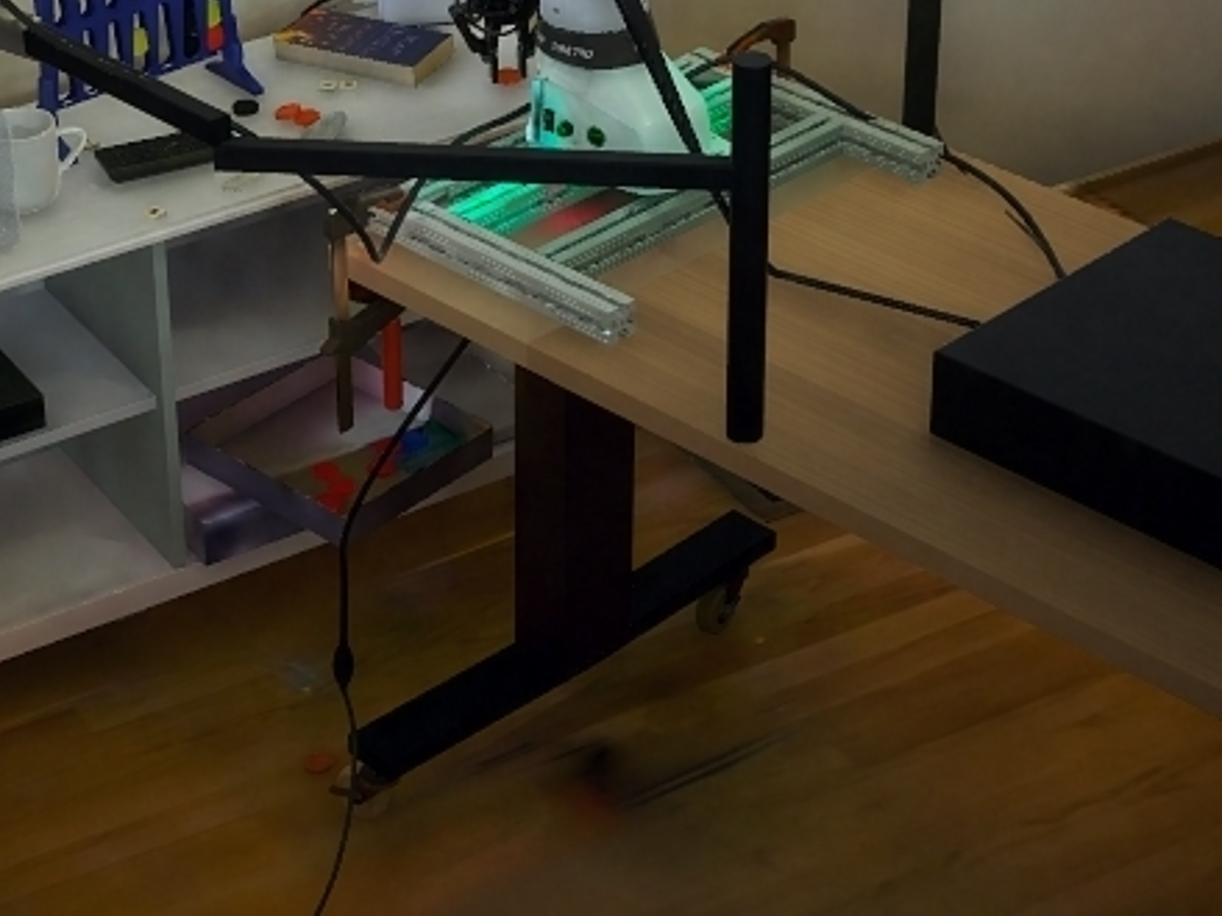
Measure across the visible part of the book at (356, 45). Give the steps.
Actual span ≈ 20.6 cm
Endpoints: (279, 31), (442, 62)
Span in pixels = √((442 - 279)² + (62 - 31)²) = 166 px
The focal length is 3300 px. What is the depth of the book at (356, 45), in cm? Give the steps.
Distance = focal length · actual span / span in pixels = 3300 · 20.6 / 166 = 409.5 cm
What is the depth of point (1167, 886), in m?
3.564
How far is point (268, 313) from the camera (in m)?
3.936
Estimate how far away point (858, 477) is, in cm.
295.1
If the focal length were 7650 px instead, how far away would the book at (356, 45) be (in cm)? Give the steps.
Distance = focal length · actual span / span in pixels = 7650 · 20.6 / 166 = 949.3 cm
